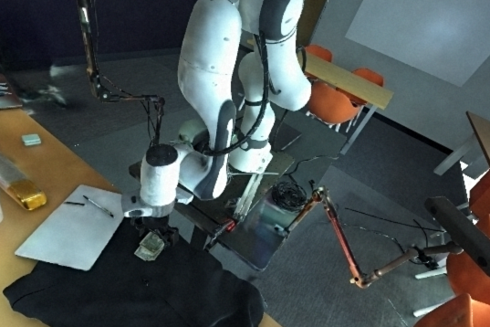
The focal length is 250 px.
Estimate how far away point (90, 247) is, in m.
0.73
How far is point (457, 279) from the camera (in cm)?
155.4
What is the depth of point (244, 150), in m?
0.93
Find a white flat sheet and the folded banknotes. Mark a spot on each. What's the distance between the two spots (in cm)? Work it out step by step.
White flat sheet: pixel (82, 244), depth ≈ 73.3 cm
Folded banknotes: pixel (149, 247), depth ≈ 77.8 cm
Gap in the image plane ≈ 18.2 cm
Depth gap = 77.8 - 73.3 = 4.5 cm
Total distance = sqrt(gap in the image plane^2 + depth gap^2) = sqrt(18.2^2 + 4.5^2) = 18.7 cm
